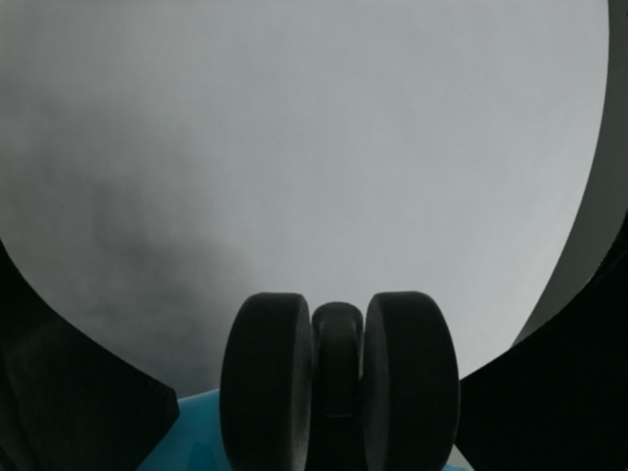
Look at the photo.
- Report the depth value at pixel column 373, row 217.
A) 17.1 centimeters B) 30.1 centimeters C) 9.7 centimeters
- A) 17.1 centimeters
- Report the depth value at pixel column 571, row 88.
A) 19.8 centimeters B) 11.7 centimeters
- A) 19.8 centimeters
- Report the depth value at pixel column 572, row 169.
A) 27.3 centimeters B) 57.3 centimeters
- A) 27.3 centimeters
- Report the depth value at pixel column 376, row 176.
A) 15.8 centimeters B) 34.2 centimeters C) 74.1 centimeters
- A) 15.8 centimeters
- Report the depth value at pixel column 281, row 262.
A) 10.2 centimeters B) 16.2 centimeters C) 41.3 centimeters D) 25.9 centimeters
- B) 16.2 centimeters
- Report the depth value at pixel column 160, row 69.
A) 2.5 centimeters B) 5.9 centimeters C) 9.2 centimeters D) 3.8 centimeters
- C) 9.2 centimeters
